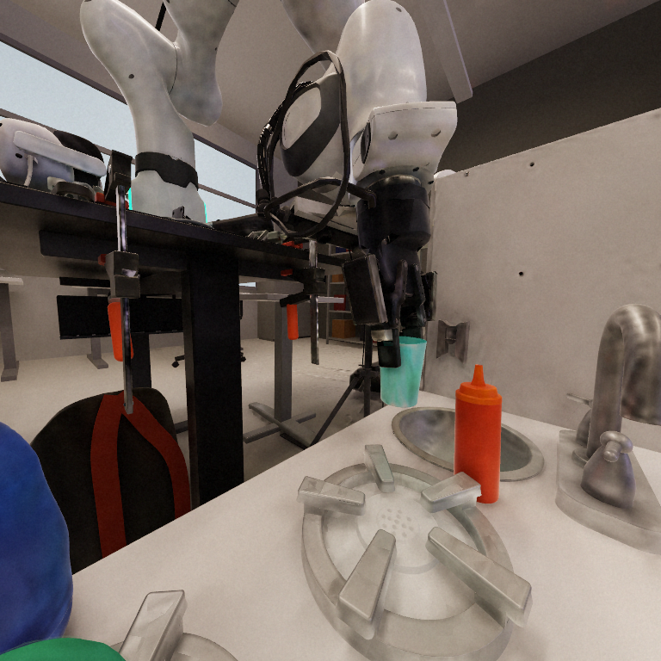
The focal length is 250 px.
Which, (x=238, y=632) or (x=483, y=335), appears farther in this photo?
(x=483, y=335)

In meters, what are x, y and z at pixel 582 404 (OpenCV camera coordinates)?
(0.332, 0.098, 0.326)

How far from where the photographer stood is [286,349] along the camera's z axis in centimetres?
115.2

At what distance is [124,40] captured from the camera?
0.444 m

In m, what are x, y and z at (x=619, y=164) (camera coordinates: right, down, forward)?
(0.340, -0.195, 0.292)

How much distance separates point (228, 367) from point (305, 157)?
336 millimetres

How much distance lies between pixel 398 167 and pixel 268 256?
0.250 metres

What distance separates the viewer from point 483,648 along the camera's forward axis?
0.109m

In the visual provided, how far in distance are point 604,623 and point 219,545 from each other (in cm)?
21.7

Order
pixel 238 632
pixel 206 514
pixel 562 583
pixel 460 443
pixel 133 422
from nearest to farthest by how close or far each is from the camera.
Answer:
1. pixel 238 632
2. pixel 562 583
3. pixel 206 514
4. pixel 460 443
5. pixel 133 422

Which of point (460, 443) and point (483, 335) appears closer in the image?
point (460, 443)

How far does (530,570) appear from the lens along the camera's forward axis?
0.501 feet

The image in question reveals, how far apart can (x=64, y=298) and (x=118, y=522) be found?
474 mm

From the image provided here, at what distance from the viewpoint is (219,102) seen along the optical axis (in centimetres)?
60.0

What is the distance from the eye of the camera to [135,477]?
19.78 inches

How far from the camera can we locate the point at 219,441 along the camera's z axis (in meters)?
0.432

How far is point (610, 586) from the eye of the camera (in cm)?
14.5
